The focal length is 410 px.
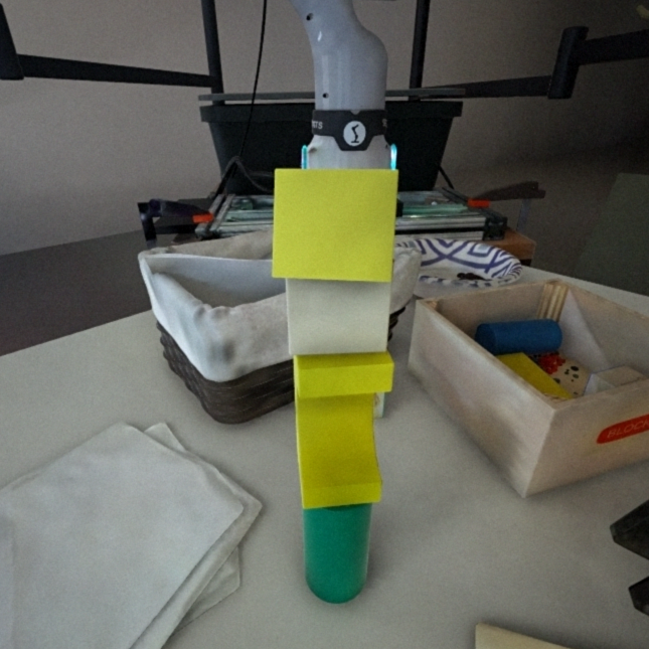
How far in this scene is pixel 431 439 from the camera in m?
0.26

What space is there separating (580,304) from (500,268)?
0.517 feet

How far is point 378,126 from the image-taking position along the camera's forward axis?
638mm

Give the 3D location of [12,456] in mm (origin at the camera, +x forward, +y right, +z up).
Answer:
(247, -193, -81)

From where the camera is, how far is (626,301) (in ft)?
1.48

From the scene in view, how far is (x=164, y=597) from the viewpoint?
0.17 metres

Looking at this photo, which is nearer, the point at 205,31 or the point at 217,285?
the point at 217,285

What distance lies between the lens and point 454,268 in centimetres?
51.8

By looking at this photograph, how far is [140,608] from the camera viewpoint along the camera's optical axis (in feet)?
0.55

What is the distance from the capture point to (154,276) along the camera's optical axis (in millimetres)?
270

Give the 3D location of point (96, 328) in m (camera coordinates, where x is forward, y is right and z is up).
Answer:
(0.393, -0.222, -0.004)

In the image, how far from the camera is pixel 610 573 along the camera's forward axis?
7.42 inches

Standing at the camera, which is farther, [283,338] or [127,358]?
[127,358]

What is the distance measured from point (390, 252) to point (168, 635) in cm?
17.3

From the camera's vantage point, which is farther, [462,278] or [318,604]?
[462,278]

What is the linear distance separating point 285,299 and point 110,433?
0.469ft

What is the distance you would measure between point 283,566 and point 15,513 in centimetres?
14.3
